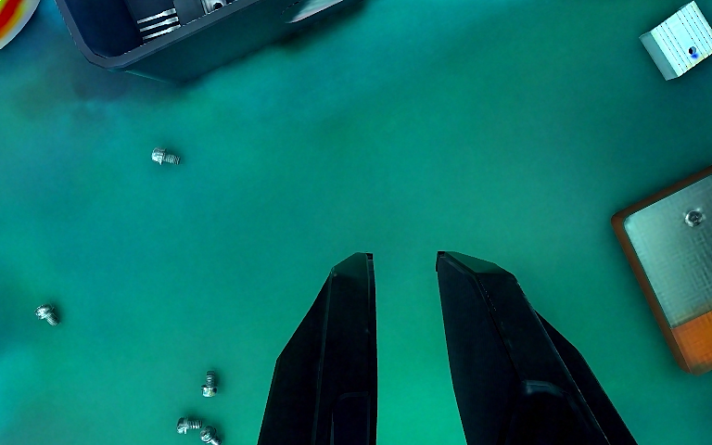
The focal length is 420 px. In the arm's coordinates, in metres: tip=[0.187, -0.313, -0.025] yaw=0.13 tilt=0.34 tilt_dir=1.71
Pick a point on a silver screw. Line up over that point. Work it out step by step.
Silver screw: pixel (46, 311)
Spot straight below the gripper: (398, 235)
Gap right in the picture ~ -0.125 m
Gap up in the picture ~ -0.026 m
Picture right, in the arm's axes = (cos(yaw), sin(yaw)) = (cos(0.13), sin(0.13)) = (0.992, 0.130)
Picture up, in the arm's axes = (-sin(yaw), cos(yaw)) = (-0.130, 0.992)
Move = gap right * picture right + gap up * picture up = -0.125 * (0.992, 0.130) + (-0.026) * (-0.130, 0.992) = (-0.121, -0.042) m
New position = tip + move = (0.187, -0.313) + (-0.121, -0.042) = (0.066, -0.355) m
Length of the move = sqrt((-0.121)**2 + (-0.042)**2) = 0.128 m
Lined up already (within 0.02 m)? 0.128 >= 0.02, so no
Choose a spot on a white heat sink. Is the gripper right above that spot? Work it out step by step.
White heat sink: pixel (677, 42)
Spot straight below the gripper: (398, 235)
Gap right in the picture ~ 0.085 m
Gap up in the picture ~ 0.062 m
Picture right, in the arm's axes = (cos(yaw), sin(yaw)) = (cos(0.13), sin(0.13)) = (0.992, 0.130)
Picture up, in the arm's axes = (-sin(yaw), cos(yaw)) = (-0.130, 0.992)
Move = gap right * picture right + gap up * picture up = 0.085 * (0.992, 0.130) + 0.062 * (-0.130, 0.992) = (0.076, 0.073) m
New position = tip + move = (0.187, -0.313) + (0.076, 0.073) = (0.263, -0.240) m
Length of the move = sqrt(0.076**2 + 0.073**2) = 0.105 m
Lined up (within 0.02 m)? 0.105 >= 0.02, so no
